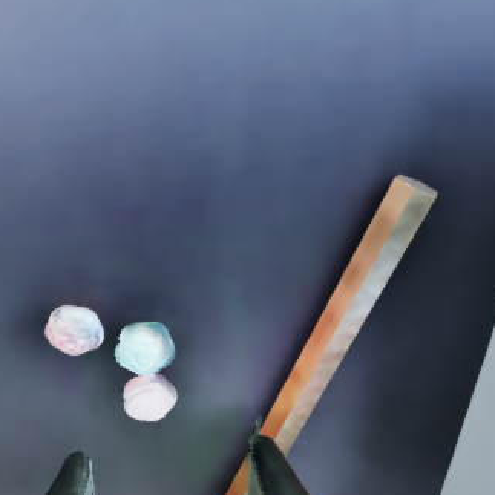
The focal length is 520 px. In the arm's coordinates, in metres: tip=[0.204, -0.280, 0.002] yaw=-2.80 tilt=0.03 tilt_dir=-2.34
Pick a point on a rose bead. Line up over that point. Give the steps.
Rose bead: pixel (157, 397)
Spot straight below the gripper: (169, 409)
Offset right in the image ≈ -0.003 m
Offset up in the image ≈ 0.010 m
Image right, in the arm's axes = (cos(yaw), sin(yaw)) = (cos(-2.80), sin(-2.80)) = (-0.942, -0.335)
Image up, in the arm's axes = (-sin(yaw), cos(yaw)) = (0.335, -0.942)
Move = offset right * image right + offset up * image up = -0.003 * (-0.942, -0.335) + 0.010 * (0.335, -0.942) = (0.006, -0.008) m
New position = tip + move = (0.204, -0.280) + (0.006, -0.008) = (0.210, -0.288) m
Distance to move = sqrt(0.006^2 + (-0.008)^2) = 0.010 m
Lined up to begin with (within 0.02 m)? 0.010 < 0.02, so yes
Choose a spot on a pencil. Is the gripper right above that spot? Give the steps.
Pencil: pixel (325, 344)
Spot straight below the gripper: (169, 409)
Offset right in the image ≈ 0.029 m
Offset up in the image ≈ 0.021 m
Image right, in the arm's axes = (cos(yaw), sin(yaw)) = (cos(-2.80), sin(-2.80)) = (-0.942, -0.335)
Image up, in the arm's axes = (-sin(yaw), cos(yaw)) = (0.335, -0.942)
Move = offset right * image right + offset up * image up = 0.029 * (-0.942, -0.335) + 0.021 * (0.335, -0.942) = (-0.020, -0.029) m
New position = tip + move = (0.204, -0.280) + (-0.020, -0.029) = (0.184, -0.309) m
Distance to move = sqrt((-0.020)^2 + (-0.029)^2) = 0.035 m
Lined up (within 0.02 m)? 0.035 >= 0.02, so no
